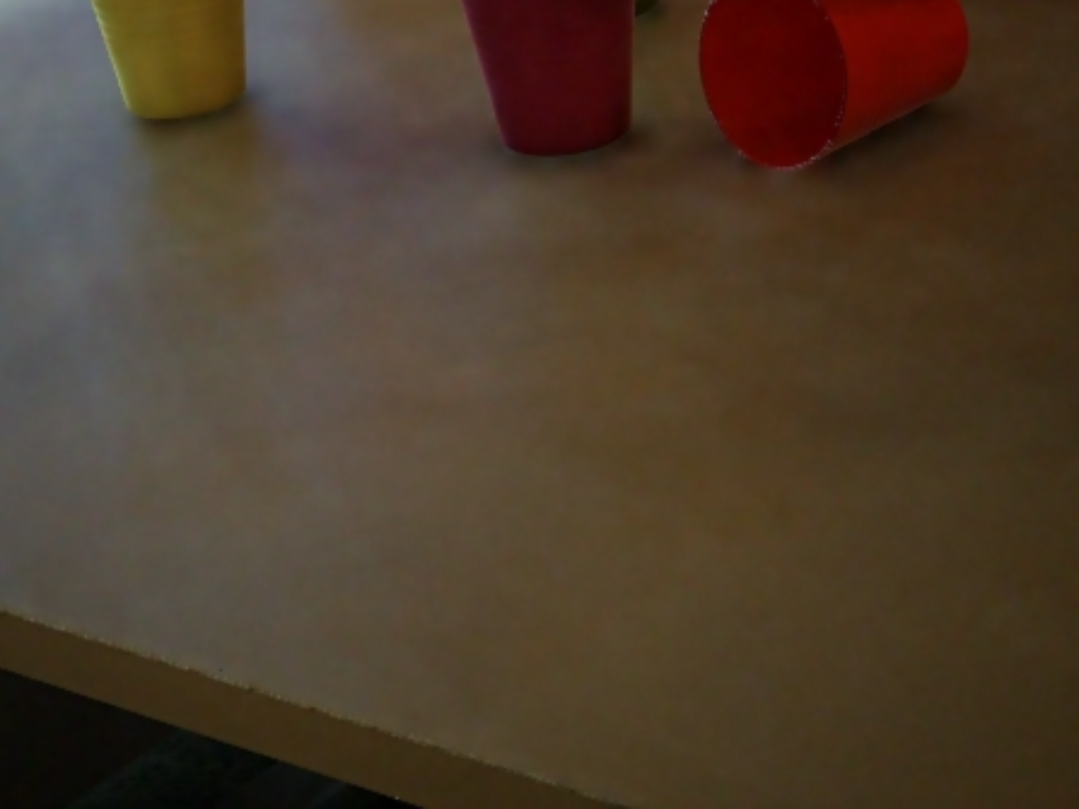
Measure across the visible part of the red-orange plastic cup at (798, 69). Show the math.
Physical span ≈ 10.1 cm
Edge pixels: (700, 73), (965, 64)
Apparent span = √((965 − 700)² + (73 − 64)²) = 265 px
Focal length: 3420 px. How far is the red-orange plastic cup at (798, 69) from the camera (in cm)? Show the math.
Depth = focal length × physical span / apparent span = 3420 × 10.1 / 265 = 130.3 cm
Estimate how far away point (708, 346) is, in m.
1.151
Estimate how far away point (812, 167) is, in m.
1.288
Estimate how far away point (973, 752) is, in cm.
88.8
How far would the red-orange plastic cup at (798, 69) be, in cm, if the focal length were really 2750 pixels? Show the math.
Depth = focal length × physical span / apparent span = 2750 × 10.1 / 265 = 104.8 cm
